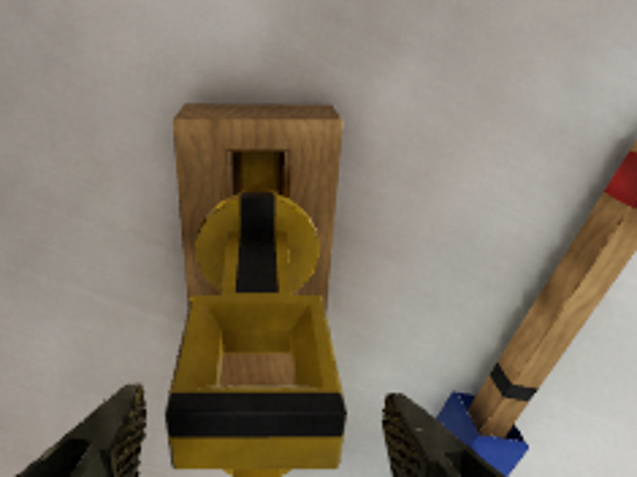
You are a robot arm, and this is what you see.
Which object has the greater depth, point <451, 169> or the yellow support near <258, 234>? point <451, 169>
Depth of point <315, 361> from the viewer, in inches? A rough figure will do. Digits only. 4
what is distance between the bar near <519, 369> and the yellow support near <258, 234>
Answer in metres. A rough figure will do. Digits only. 0.17
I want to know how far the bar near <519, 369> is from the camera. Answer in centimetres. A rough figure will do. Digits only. 24
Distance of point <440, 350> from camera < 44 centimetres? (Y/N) Y
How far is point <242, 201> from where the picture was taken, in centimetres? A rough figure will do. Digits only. 14
